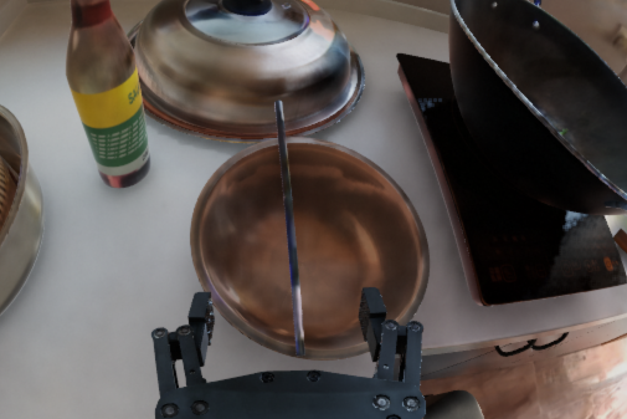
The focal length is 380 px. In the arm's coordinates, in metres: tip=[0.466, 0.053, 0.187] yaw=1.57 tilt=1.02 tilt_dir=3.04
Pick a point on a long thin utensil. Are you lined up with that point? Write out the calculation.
Long thin utensil: pixel (297, 327)
Where the gripper would land if lowered straight down: (263, 346)
Gap right in the picture ~ 0.024 m
Gap up in the picture ~ 0.012 m
Picture right, in the arm's axes = (cos(yaw), sin(yaw)) = (cos(1.57), sin(1.57)) = (0.001, 1.000)
Picture up, in the arm's axes = (-sin(yaw), cos(yaw)) = (-1.000, 0.001)
Move = gap right * picture right + gap up * picture up = 0.024 * (0.001, 1.000) + 0.012 * (-1.000, 0.001) = (-0.012, 0.024) m
Goal = tip + move = (0.466, 0.053) + (-0.012, 0.024) = (0.454, 0.077) m
Distance to move = sqrt((-0.012)**2 + 0.024**2) = 0.027 m
Lined up (within 0.02 m)? 0.027 >= 0.02, so no
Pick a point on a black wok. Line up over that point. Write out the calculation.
Black wok: pixel (589, 164)
Where the gripper would land if lowered straight down: (263, 346)
Gap right in the picture ~ 0.243 m
Gap up in the picture ~ 0.091 m
Picture right, in the arm's axes = (cos(yaw), sin(yaw)) = (cos(1.57), sin(1.57)) = (0.001, 1.000)
Picture up, in the arm's axes = (-sin(yaw), cos(yaw)) = (-1.000, 0.001)
Move = gap right * picture right + gap up * picture up = 0.243 * (0.001, 1.000) + 0.091 * (-1.000, 0.001) = (-0.091, 0.243) m
Goal = tip + move = (0.466, 0.053) + (-0.091, 0.243) = (0.375, 0.296) m
Distance to move = sqrt((-0.091)**2 + 0.243**2) = 0.259 m
Lined up to begin with (within 0.02 m)? 0.259 >= 0.02, so no
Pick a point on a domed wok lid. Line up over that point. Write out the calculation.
Domed wok lid: pixel (211, 65)
Where the gripper would land if lowered straight down: (263, 346)
Gap right in the picture ~ -0.054 m
Gap up in the picture ~ 0.298 m
Picture right, in the arm's axes = (cos(yaw), sin(yaw)) = (cos(1.57), sin(1.57)) = (0.001, 1.000)
Picture up, in the arm's axes = (-sin(yaw), cos(yaw)) = (-1.000, 0.001)
Move = gap right * picture right + gap up * picture up = -0.054 * (0.001, 1.000) + 0.298 * (-1.000, 0.001) = (-0.298, -0.054) m
Goal = tip + move = (0.466, 0.053) + (-0.298, -0.054) = (0.168, -0.001) m
Distance to move = sqrt((-0.298)**2 + (-0.054)**2) = 0.303 m
Lined up to begin with (within 0.02 m)? 0.303 >= 0.02, so no
